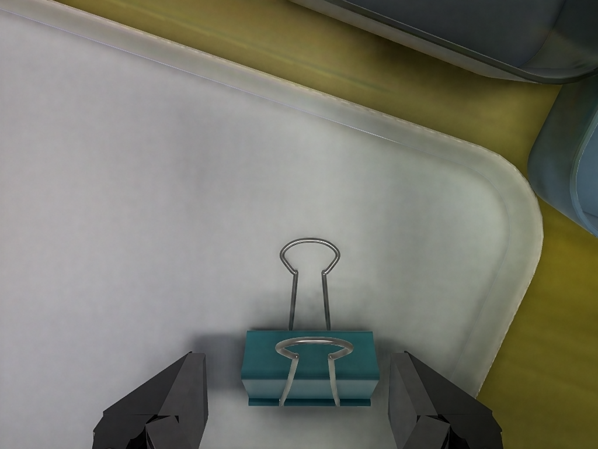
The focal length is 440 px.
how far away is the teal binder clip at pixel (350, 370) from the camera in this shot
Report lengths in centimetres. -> 15.9 cm.
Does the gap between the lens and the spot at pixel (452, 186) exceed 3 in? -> Yes.
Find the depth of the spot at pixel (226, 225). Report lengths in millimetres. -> 170 mm.
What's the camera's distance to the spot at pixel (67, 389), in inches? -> 7.3 in.
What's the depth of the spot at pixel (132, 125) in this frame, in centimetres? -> 16.2 cm.
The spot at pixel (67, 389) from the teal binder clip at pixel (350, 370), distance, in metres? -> 0.120 m.
